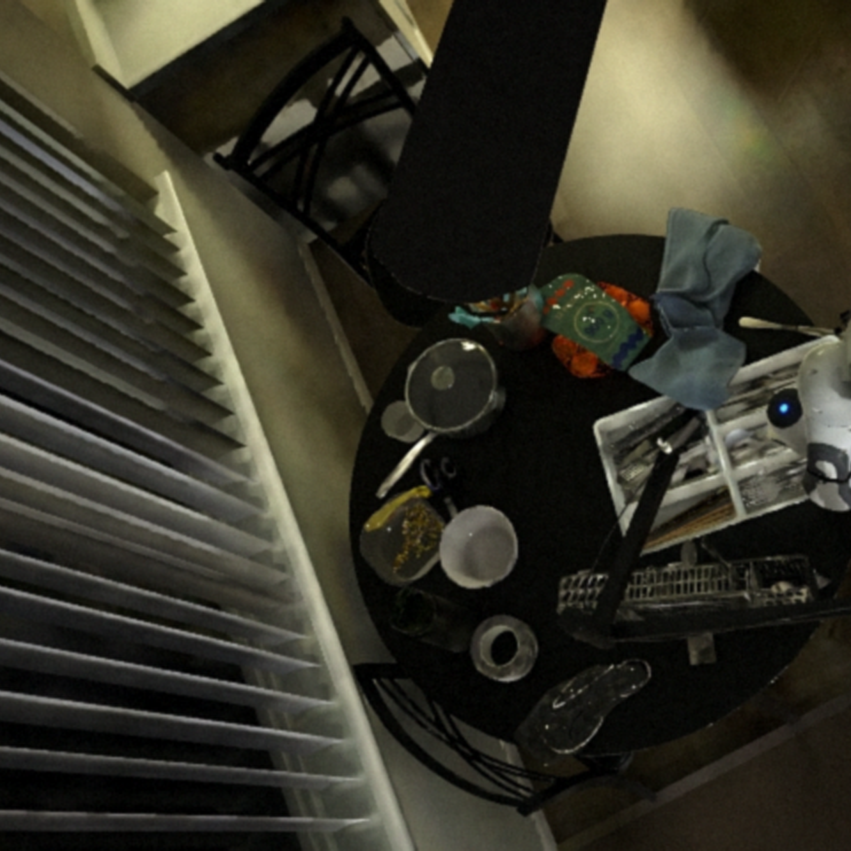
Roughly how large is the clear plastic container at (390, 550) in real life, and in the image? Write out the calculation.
Physical span ~ 16.9 cm
Opposite edges: (374, 569), (434, 510)
Span in the image = sqrt((434 - 374)**2 + (569 - 510)**2) = 84 px
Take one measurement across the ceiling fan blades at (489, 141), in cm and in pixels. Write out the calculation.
Physical span ~ 14.4 cm
Opposite edges: (411, 121), (564, 161)
Span in the image = sqrt((564 - 411)**2 + (161 - 121)**2) = 158 px
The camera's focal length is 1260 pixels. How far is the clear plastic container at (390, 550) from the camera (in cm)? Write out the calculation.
Depth = focal length * physical span / span in the image = 1260 * 16.9 / 84 = 253.5 cm
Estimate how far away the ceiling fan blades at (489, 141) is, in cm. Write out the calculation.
Depth = focal length * physical span / span in the image = 1260 * 14.4 / 158 = 114.8 cm
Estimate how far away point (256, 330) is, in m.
3.013
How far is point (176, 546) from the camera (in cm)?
216.6
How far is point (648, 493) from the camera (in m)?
1.569
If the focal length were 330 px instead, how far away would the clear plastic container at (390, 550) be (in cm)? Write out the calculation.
Depth = focal length * physical span / span in the image = 330 * 16.9 / 84 = 66.4 cm
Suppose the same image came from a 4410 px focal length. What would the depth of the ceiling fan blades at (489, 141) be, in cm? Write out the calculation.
Depth = focal length * physical span / span in the image = 4410 * 14.4 / 158 = 401.9 cm
